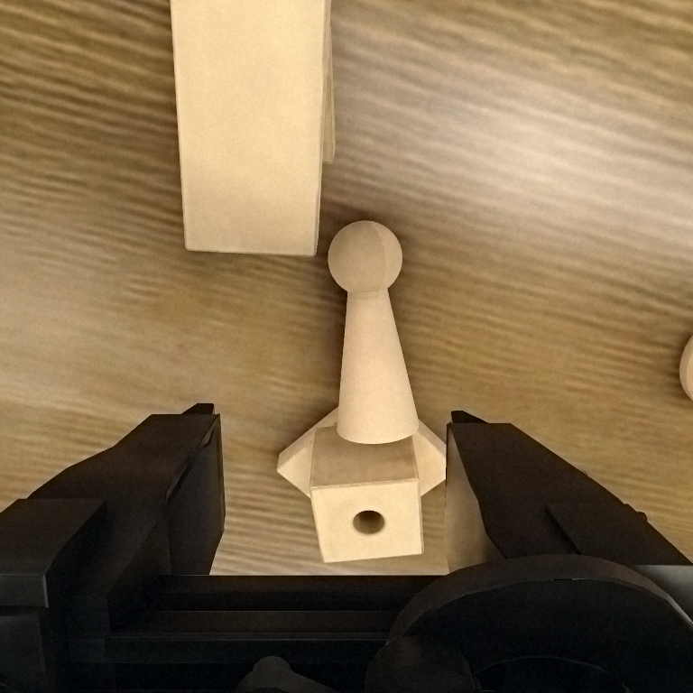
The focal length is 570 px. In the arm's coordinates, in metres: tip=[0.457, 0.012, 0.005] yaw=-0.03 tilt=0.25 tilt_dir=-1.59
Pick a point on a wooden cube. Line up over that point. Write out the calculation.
Wooden cube: at (348, 489)
Spot straight below the gripper: (338, 304)
Offset right in the picture ≈ 0.003 m
Offset up in the picture ≈ -0.039 m
Picture right, in the arm's axes = (cos(yaw), sin(yaw)) = (cos(-0.03), sin(-0.03)) = (1.000, -0.030)
Picture up, in the arm's axes = (-sin(yaw), cos(yaw)) = (0.030, 1.000)
Move = offset right × picture right + offset up × picture up = 0.003 × (1.000, -0.030) + (-0.039) × (0.030, 1.000) = (0.002, -0.039) m
Goal = tip + move = (0.457, 0.012) + (0.002, -0.039) = (0.459, -0.027) m
Distance to move = √(0.002² + (-0.039)²) = 0.039 m
Lined up before the move (within 0.02 m)? 0.039 ≥ 0.02, so no
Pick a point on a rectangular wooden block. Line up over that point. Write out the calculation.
Rectangular wooden block: at (247, 169)
Spot straight below the gripper: (338, 304)
Offset right in the picture ≈ -0.017 m
Offset up in the picture ≈ 0.047 m
Picture right, in the arm's axes = (cos(yaw), sin(yaw)) = (cos(-0.03), sin(-0.03)) = (1.000, -0.030)
Picture up, in the arm's axes = (-sin(yaw), cos(yaw)) = (0.030, 1.000)
Move = offset right × picture right + offset up × picture up = -0.017 × (1.000, -0.030) + 0.047 × (0.030, 1.000) = (-0.016, 0.048) m
Goal = tip + move = (0.457, 0.012) + (-0.016, 0.048) = (0.441, 0.060) m
Distance to move = √((-0.016)² + 0.048²) = 0.051 m
Lined up before the move (within 0.02 m)? 0.051 ≥ 0.02, so no
